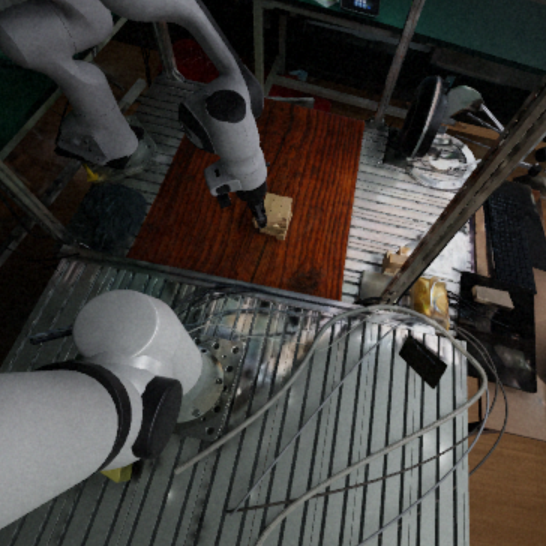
Which of these is closer to the viewer: pixel (8, 240) or the dark grey cloth at pixel (105, 213)?
Answer:
The dark grey cloth at pixel (105, 213)
Which of these is closer to the viewer: pixel (150, 354) or pixel (182, 161)?
Answer:
Pixel (150, 354)
Which of these is closer to the viewer: pixel (473, 306) or pixel (246, 386)?
Answer:
Pixel (246, 386)
Which of these is closer to the viewer: pixel (219, 152) or pixel (477, 263)?
Answer:
Pixel (219, 152)
Estimate the distance between the camera and the keyboard at pixel (501, 209). [centimeters]
Answer:
115.1 cm
